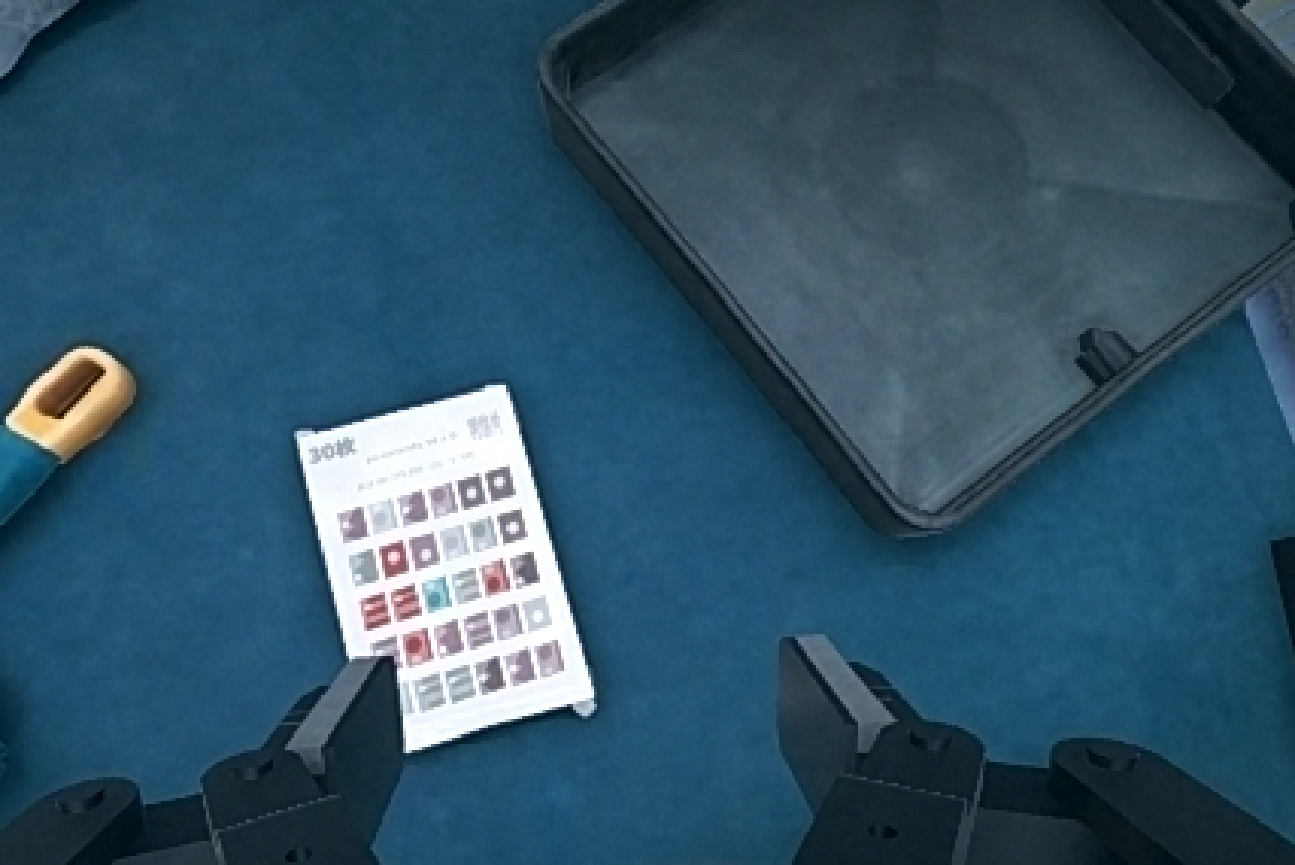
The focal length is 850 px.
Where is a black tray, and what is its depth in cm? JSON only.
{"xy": [947, 280], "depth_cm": 40.3}
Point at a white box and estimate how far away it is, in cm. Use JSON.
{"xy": [471, 608], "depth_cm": 36.2}
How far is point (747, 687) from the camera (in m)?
0.374
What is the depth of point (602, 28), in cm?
39.4
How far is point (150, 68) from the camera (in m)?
0.426
